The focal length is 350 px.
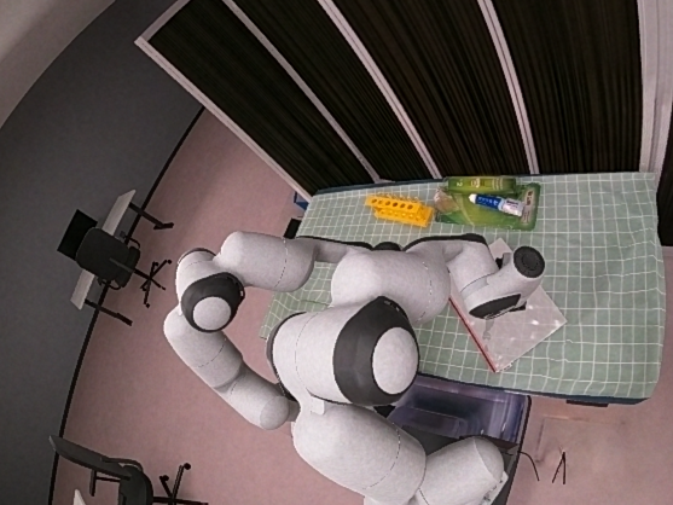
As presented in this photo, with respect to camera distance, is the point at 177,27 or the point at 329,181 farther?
the point at 329,181

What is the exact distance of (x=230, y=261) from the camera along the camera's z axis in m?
0.621

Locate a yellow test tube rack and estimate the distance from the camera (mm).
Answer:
[413, 212], 1121 mm

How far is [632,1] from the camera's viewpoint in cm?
41.1

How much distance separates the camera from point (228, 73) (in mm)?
1296

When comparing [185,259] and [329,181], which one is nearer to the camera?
[185,259]

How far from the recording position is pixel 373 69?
119.6 centimetres

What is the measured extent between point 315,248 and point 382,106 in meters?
0.923

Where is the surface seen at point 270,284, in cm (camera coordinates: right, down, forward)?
(-12.9, 6.2, 66.5)

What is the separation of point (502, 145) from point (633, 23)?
85.9 centimetres

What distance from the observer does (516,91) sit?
101.2 cm

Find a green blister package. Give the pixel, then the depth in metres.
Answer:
[462,212], 1.073 metres

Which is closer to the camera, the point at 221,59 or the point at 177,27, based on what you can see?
the point at 177,27

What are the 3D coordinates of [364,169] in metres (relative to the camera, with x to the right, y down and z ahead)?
(0.162, -0.487, 2.010)

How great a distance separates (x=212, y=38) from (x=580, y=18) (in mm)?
1324

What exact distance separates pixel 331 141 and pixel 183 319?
4.601ft

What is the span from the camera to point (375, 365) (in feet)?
1.018

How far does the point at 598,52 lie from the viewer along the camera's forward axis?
0.614 metres

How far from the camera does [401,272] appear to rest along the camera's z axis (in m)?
0.432
